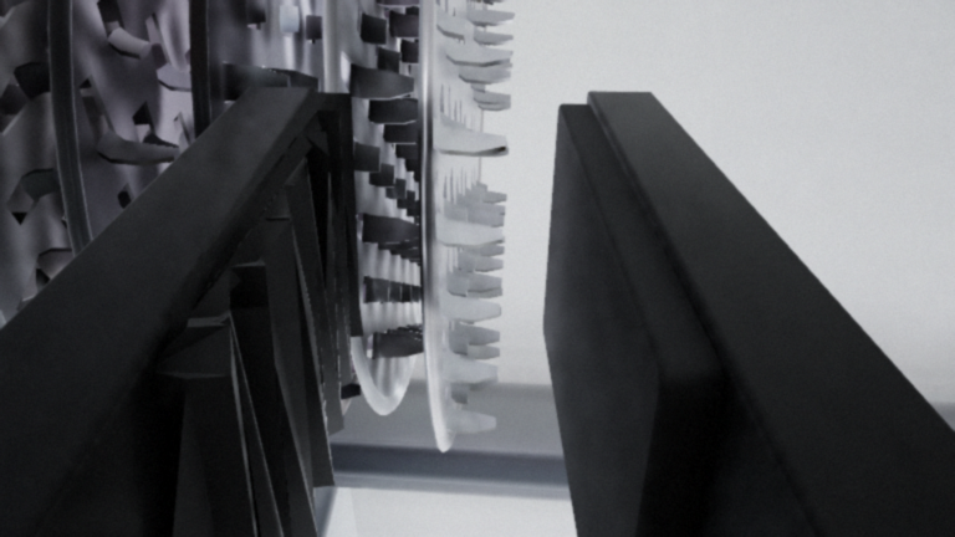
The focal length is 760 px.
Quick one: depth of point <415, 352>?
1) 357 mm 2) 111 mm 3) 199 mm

2) 111 mm

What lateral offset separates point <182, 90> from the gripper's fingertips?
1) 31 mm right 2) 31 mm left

2) 31 mm left

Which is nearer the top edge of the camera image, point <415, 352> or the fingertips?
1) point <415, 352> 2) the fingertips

2) the fingertips

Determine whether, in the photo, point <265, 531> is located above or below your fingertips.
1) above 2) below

2) below

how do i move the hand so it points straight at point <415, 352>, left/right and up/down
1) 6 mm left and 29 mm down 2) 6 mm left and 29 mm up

1) 6 mm left and 29 mm down

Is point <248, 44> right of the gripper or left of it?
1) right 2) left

2) left

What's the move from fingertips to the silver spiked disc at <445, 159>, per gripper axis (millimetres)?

1 mm left, 4 mm up and 8 mm forward.

